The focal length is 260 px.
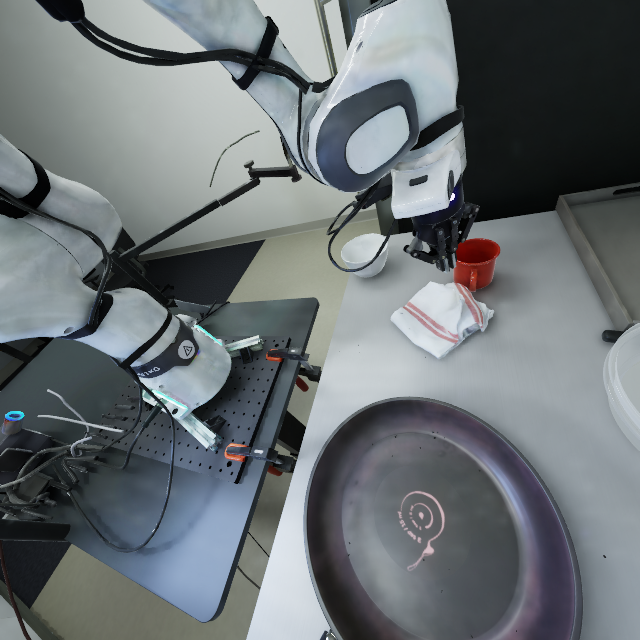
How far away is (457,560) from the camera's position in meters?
0.331

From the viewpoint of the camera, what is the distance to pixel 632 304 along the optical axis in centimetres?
45.6

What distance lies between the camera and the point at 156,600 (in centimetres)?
119.7

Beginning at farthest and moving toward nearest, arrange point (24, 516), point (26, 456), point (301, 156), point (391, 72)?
point (26, 456)
point (24, 516)
point (301, 156)
point (391, 72)

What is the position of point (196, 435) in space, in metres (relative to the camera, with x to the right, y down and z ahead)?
(-0.237, 0.221, 0.500)

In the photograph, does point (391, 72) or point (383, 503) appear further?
point (383, 503)

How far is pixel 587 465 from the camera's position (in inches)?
13.77

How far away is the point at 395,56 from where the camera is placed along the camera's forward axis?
0.773ft

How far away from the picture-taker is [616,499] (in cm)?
32.2

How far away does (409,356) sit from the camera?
54.2cm

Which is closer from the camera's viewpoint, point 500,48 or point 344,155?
point 344,155

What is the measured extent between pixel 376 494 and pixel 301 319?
15.61 inches

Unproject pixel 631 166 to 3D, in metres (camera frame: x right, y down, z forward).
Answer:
(0.738, -0.364, 0.618)

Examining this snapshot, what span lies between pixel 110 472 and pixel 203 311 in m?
0.427

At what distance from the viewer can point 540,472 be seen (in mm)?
361

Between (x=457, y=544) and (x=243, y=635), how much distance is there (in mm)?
1264

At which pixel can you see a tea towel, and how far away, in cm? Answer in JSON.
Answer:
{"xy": [443, 319], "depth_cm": 54.5}

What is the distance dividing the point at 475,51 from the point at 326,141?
0.577m
